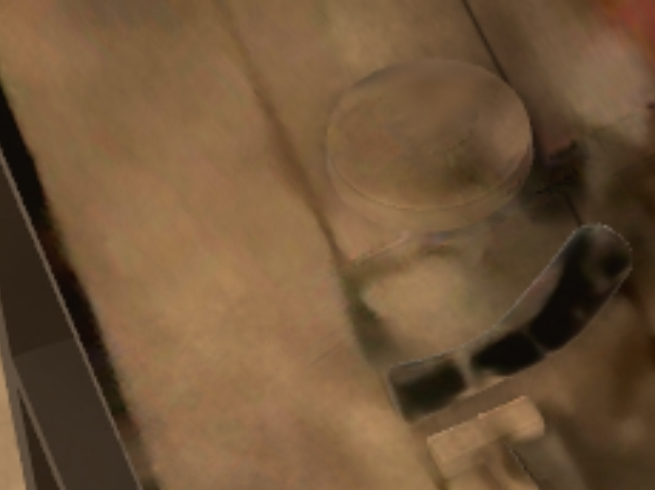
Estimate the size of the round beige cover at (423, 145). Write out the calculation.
Actual size ≈ 12.0 cm
Edges: (328, 145), (532, 145)
Size in the image = 532 − 328 = 204 px
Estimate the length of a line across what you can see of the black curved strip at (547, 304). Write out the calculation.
Actual size ≈ 17.2 cm
Edges: (398, 416), (628, 245)
Size in the image = √((628 − 398)² + (416 − 245)²) = 287 px
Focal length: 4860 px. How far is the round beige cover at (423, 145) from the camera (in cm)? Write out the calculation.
Distance = focal length × actual size / size in the image = 4860 × 12.0 / 204 = 285.9 cm
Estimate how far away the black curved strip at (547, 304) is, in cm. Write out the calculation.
Distance = focal length × actual size / size in the image = 4860 × 17.2 / 287 = 291.3 cm
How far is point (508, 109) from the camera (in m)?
2.866
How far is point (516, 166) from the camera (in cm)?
284.5
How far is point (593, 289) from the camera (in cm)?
277.0
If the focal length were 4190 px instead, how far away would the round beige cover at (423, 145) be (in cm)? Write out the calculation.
Distance = focal length × actual size / size in the image = 4190 × 12.0 / 204 = 246.5 cm
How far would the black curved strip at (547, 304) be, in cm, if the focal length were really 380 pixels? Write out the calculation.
Distance = focal length × actual size / size in the image = 380 × 17.2 / 287 = 22.8 cm
